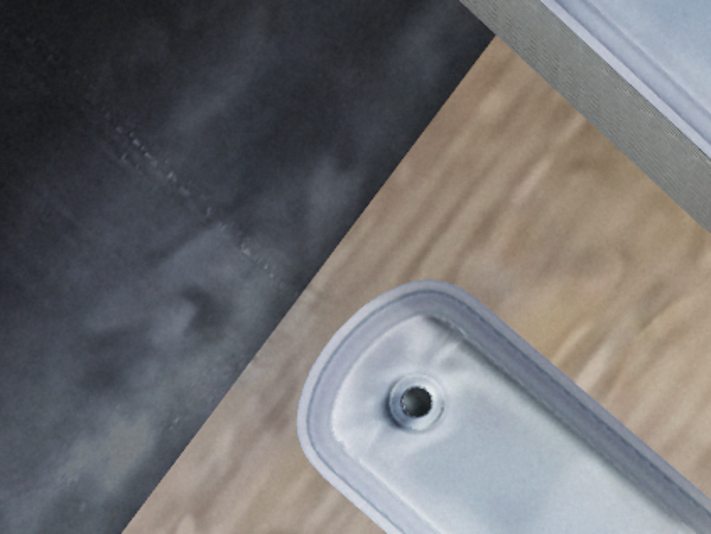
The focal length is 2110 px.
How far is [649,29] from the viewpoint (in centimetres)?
34.2

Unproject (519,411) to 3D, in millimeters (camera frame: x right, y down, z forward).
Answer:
(26, 23, 337)

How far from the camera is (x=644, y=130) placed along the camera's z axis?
0.367 metres

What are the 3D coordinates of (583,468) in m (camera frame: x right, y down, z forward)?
(0.036, 0.032, 0.335)

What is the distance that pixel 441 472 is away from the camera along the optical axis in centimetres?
33.7

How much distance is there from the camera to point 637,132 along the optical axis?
37.3 centimetres

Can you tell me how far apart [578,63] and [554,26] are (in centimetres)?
1.3

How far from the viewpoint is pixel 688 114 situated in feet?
1.115

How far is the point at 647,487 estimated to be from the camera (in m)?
0.334

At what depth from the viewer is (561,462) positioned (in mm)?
335

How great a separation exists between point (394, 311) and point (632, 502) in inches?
1.90

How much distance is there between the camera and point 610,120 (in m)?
0.387

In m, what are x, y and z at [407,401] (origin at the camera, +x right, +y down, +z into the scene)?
(0.008, 0.022, 0.340)

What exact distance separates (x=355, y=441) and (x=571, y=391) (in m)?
0.035

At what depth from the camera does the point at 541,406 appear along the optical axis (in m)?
0.337
